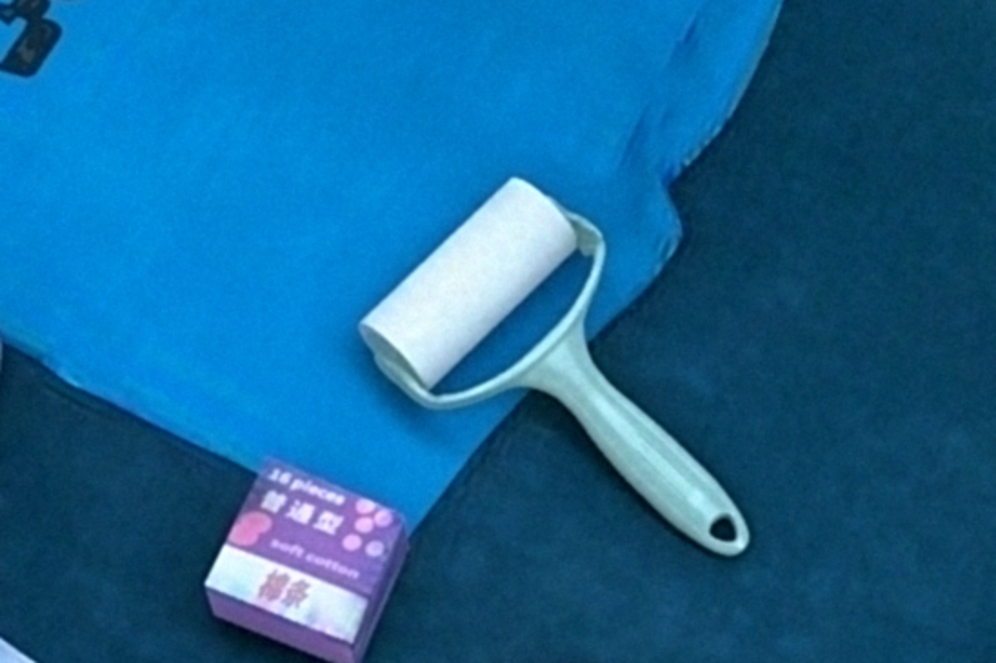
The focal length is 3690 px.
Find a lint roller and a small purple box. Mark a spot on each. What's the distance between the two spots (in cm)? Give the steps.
Lint roller: pixel (540, 233), depth ≈ 166.4 cm
Small purple box: pixel (269, 573), depth ≈ 161.2 cm
Difference in the image plane ≈ 19.3 cm
Depth difference = 166.4 − 161.2 = 5.2 cm
Distance = √(difference in the image plane² + depth difference²) = √(19.3² + 5.2²) = 20.0 cm
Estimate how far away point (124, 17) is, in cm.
176.2
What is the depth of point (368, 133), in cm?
173.1
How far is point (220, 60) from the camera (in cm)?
175.0
